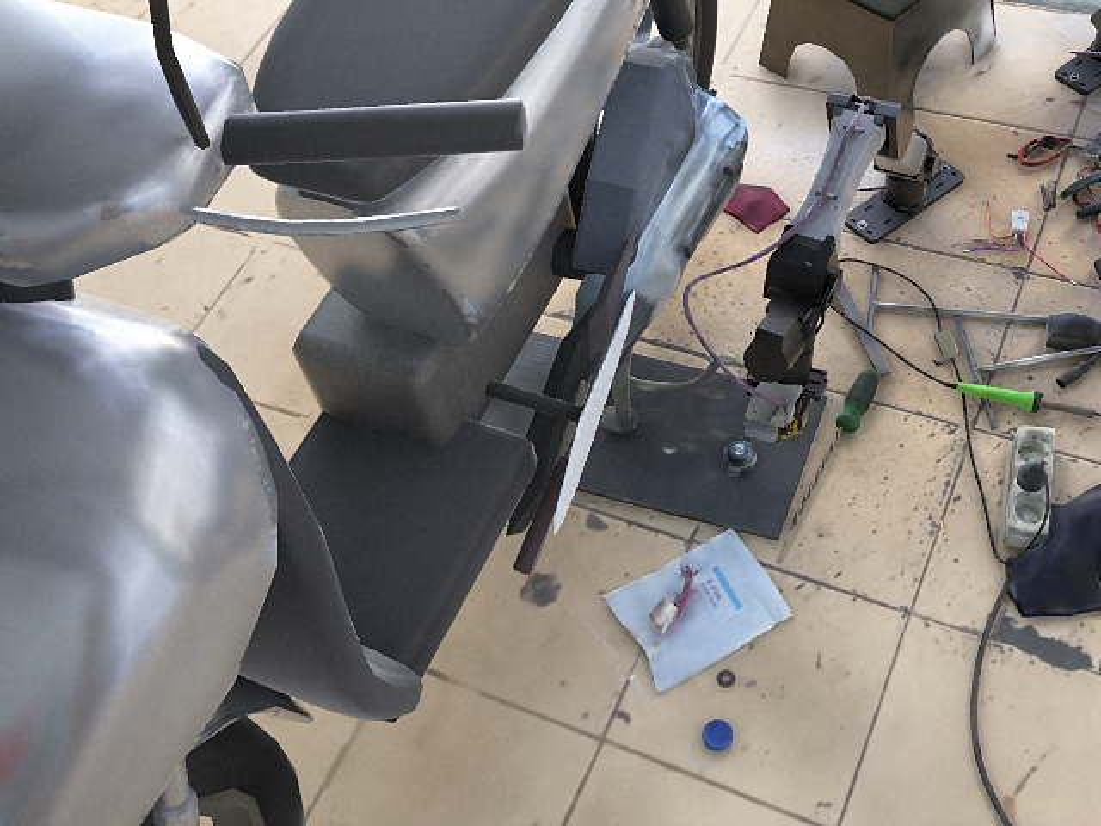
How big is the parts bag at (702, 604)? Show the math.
Physical span ≈ 19.1 cm
Edge pixels: (638, 641), (763, 570)
Span in pixels = sqrt((763 - 638)^2 + (641 - 570)^2) = 144 px
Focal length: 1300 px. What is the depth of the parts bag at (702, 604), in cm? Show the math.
Depth = focal length * physical span / span in pixels = 1300 * 19.1 / 144 = 172.4 cm
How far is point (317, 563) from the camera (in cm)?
99.9
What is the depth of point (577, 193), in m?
1.69
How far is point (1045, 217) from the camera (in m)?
1.97
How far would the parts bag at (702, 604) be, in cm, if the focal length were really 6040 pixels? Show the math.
Depth = focal length * physical span / span in pixels = 6040 * 19.1 / 144 = 801.1 cm
